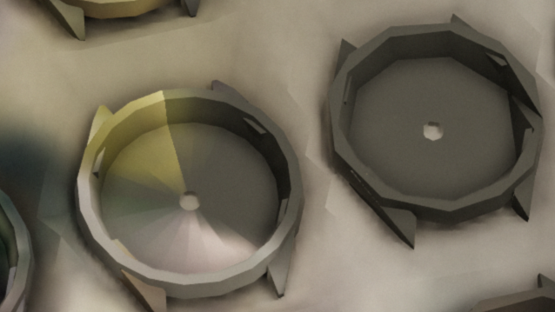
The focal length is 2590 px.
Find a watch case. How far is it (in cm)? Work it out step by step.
Pixel: (236, 147)
Endpoints: (80, 227), (301, 174)
Size in pixels = sqrt((301 - 80)**2 + (227 - 174)**2) = 227 px
Actual size ~ 4.6 cm
Depth = focal length * actual size / size in pixels = 2590 * 4.6 / 227 = 52.5 cm
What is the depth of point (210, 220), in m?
0.525
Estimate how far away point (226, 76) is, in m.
0.542
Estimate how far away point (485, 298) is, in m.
0.521
